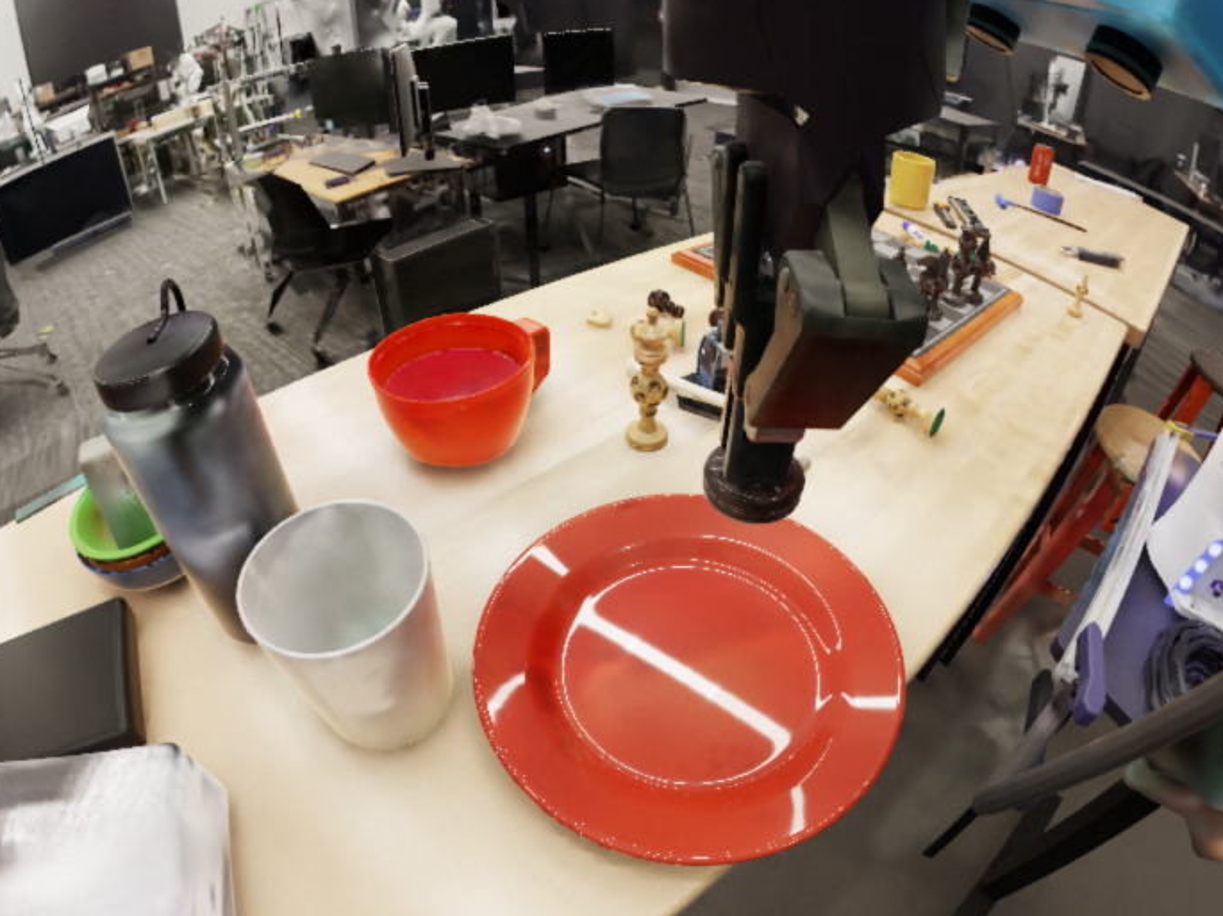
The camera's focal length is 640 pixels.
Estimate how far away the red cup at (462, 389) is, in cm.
51.0
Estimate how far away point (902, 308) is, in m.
0.111
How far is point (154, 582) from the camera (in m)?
0.400
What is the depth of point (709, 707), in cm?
34.8
